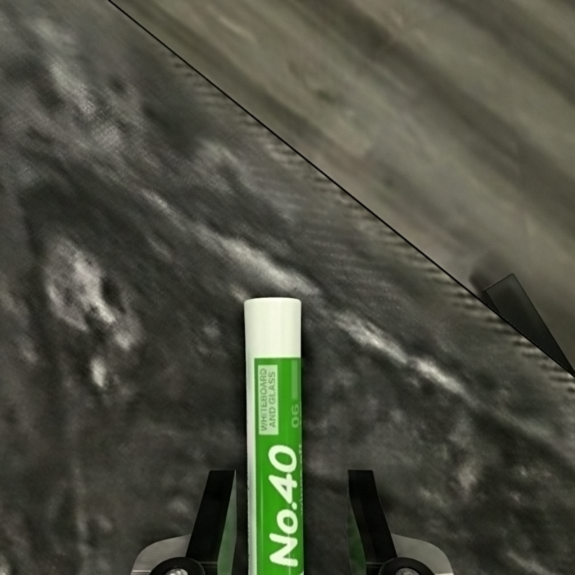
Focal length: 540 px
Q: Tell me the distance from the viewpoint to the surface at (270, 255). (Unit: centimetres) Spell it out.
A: nineteen centimetres
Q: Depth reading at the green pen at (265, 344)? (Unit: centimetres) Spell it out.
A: sixteen centimetres
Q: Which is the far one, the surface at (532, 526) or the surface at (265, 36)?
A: the surface at (265, 36)
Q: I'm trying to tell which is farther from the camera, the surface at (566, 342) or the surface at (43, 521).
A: the surface at (566, 342)
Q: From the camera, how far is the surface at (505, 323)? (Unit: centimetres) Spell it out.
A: eighteen centimetres
